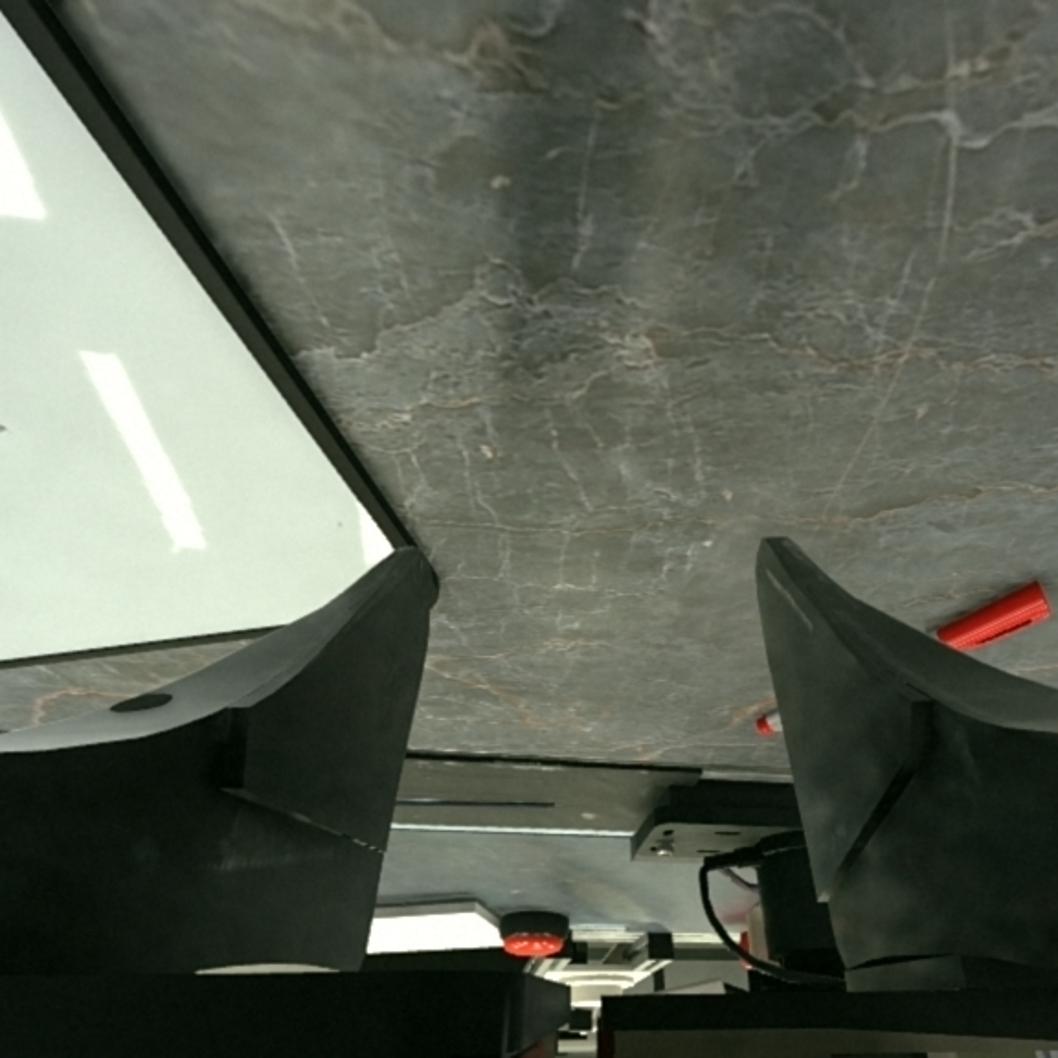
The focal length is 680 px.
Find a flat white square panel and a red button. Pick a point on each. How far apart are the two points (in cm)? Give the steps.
Flat white square panel: pixel (419, 930), depth ≈ 69.4 cm
Red button: pixel (533, 924), depth ≈ 66.9 cm
Offset across the image ≈ 12.1 cm
Depth offset = 69.4 - 66.9 = 2.5 cm
Total distance = sqrt(offset across the image^2 + depth offset^2) = sqrt(12.1^2 + 2.5^2) = 12.4 cm
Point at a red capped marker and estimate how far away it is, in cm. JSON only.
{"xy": [990, 629], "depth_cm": 25.2}
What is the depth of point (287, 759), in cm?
8.6
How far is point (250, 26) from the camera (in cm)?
11.4
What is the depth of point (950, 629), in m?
0.262
